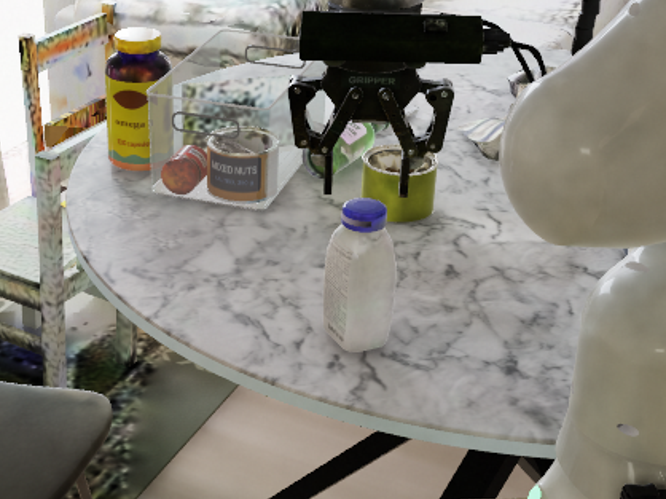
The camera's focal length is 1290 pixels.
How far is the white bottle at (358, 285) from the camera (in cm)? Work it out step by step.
True size ~ 11.5 cm
Edges: (356, 352), (361, 232)
Apparent size = sqrt((361 - 356)**2 + (352 - 232)**2) = 120 px
Distance = focal length * true size / apparent size = 1290 * 11.5 / 120 = 123.6 cm
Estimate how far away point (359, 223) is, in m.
1.150
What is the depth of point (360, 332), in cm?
118.2
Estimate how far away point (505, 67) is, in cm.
189.2
